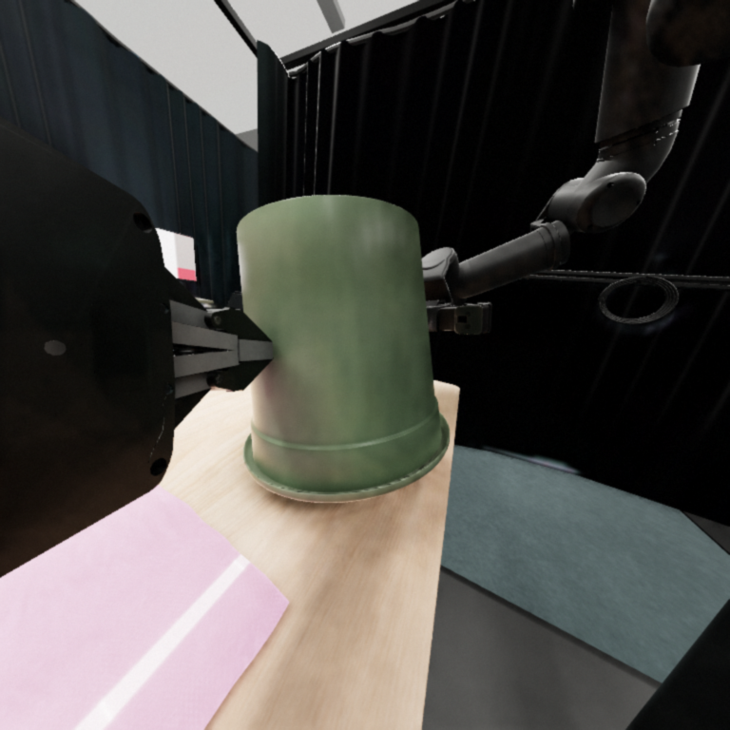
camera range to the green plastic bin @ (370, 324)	15.0cm
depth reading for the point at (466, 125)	106.7cm
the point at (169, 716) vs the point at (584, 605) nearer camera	the point at (169, 716)
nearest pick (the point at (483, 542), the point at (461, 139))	the point at (483, 542)
